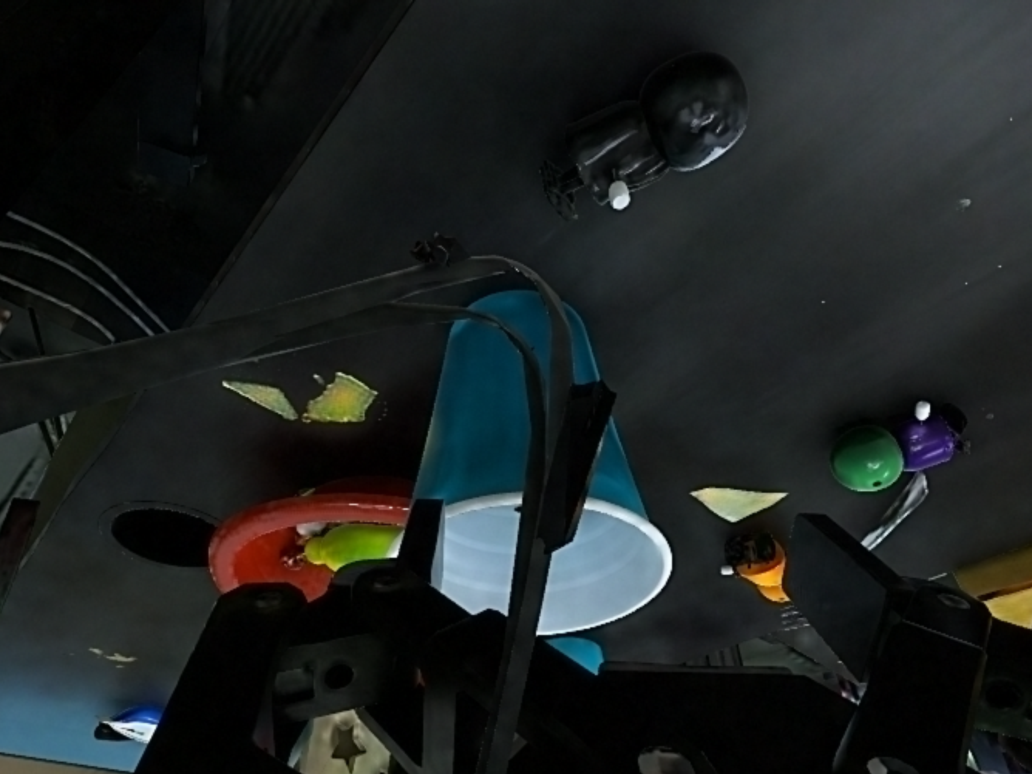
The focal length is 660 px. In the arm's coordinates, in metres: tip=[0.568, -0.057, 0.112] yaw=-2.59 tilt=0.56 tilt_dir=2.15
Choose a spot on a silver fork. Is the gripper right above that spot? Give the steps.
Silver fork: at (909, 496)
Spot straight below the gripper: (568, 235)
Error right in the picture ≈ 0.217 m
Error up in the picture ≈ -0.153 m
Picture right, in the arm's axes = (cos(yaw), sin(yaw)) = (cos(-2.59), sin(-2.59)) = (-0.852, -0.524)
Picture up, in the arm's axes = (-sin(yaw), cos(yaw)) = (0.524, -0.852)
Move = error right · picture right + error up · picture up = 0.217 · (-0.852, -0.524) + (-0.153) · (0.524, -0.852) = (-0.265, 0.017) m
Target = tip + move = (0.568, -0.057) + (-0.265, 0.017) = (0.303, -0.040) m
Distance to move = √((-0.265)² + 0.017²) = 0.266 m
Lined up (within 0.02 m)? 0.266 ≥ 0.02, so no
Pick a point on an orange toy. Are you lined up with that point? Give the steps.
Orange toy: at (763, 552)
Spot straight below the gripper: (568, 235)
Error right in the picture ≈ 0.150 m
Error up in the picture ≈ -0.206 m
Picture right, in the arm's axes = (cos(yaw), sin(yaw)) = (cos(-2.59), sin(-2.59)) = (-0.852, -0.524)
Picture up, in the arm's axes = (-sin(yaw), cos(yaw)) = (0.524, -0.852)
Move = error right · picture right + error up · picture up = 0.150 · (-0.852, -0.524) + (-0.206) · (0.524, -0.852) = (-0.236, 0.097) m
Target = tip + move = (0.568, -0.057) + (-0.236, 0.097) = (0.332, 0.040) m
Distance to move = √((-0.236)² + 0.097²) = 0.255 m
Lined up (within 0.02 m)? 0.255 ≥ 0.02, so no
